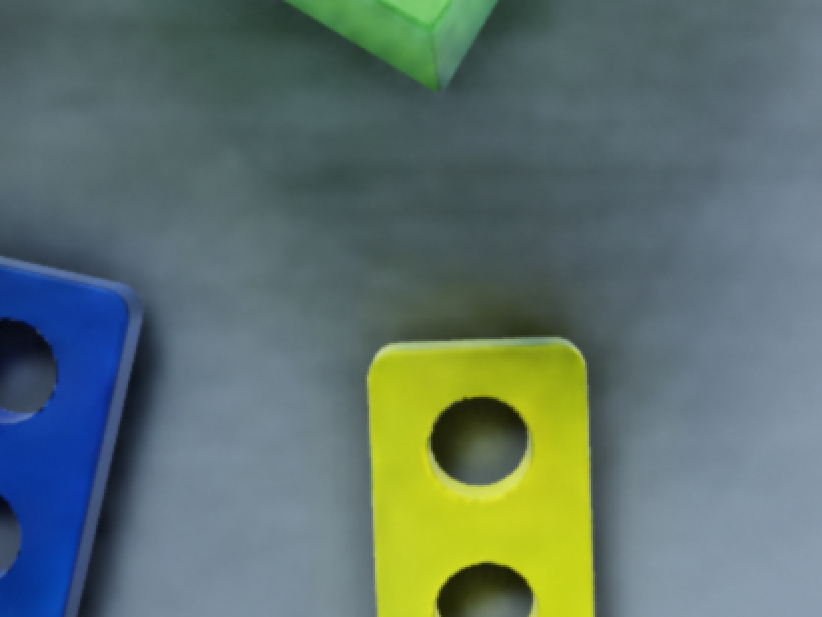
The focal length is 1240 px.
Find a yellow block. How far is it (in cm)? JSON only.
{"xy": [516, 513], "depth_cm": 14.8}
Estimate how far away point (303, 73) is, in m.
0.153
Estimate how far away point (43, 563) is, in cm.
14.6
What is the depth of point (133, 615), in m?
0.155
